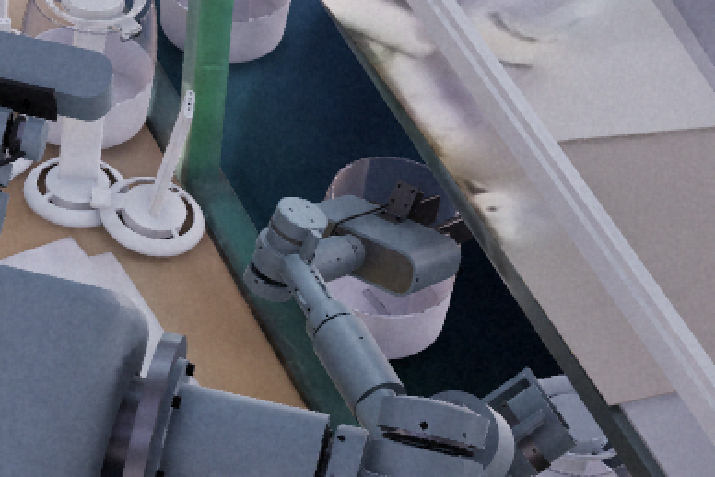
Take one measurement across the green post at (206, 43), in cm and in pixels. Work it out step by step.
Actual size ≈ 5.1 cm
Opposite edges: (184, 42), (229, 45)
Size in the image = sqrt((229 - 184)^2 + (45 - 42)^2) = 45 px
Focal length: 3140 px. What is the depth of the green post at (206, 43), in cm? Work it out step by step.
Depth = focal length * actual size / size in the image = 3140 * 5.1 / 45 = 355.9 cm
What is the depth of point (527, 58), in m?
3.069
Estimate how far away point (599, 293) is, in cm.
280.9
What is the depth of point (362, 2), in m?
3.127
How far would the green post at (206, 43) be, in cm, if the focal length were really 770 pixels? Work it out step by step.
Depth = focal length * actual size / size in the image = 770 * 5.1 / 45 = 87.3 cm
